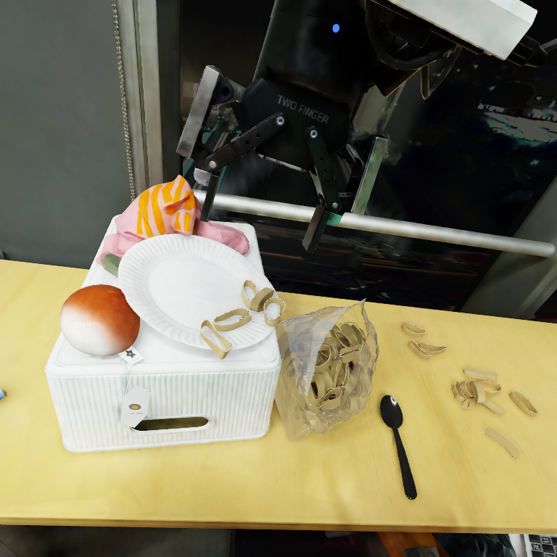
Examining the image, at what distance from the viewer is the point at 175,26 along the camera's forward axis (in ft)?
2.023

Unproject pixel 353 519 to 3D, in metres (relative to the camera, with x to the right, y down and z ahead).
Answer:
(0.100, 0.322, 0.442)

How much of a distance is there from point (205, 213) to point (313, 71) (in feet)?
0.403

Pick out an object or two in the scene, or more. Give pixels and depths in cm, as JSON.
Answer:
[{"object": "rubber band pack", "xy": [309, 373], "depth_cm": 42.1}, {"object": "black spoon", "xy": [389, 413], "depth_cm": 57.6}]

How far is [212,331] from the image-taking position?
0.413 meters

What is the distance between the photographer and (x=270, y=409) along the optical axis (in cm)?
47.9

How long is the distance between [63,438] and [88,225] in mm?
436

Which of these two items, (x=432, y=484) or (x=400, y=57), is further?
(x=432, y=484)

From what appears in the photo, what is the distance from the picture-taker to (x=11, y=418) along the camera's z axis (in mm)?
464

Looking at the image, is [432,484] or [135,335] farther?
[432,484]

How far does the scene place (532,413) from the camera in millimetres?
621

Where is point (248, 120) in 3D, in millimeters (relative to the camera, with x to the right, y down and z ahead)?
(-22, -113, 237)

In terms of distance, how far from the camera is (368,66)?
219mm

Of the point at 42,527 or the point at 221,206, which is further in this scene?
the point at 42,527

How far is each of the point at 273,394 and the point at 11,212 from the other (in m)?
0.655

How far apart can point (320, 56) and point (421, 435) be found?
57.5 centimetres

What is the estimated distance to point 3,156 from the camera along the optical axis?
611 mm

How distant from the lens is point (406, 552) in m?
0.290
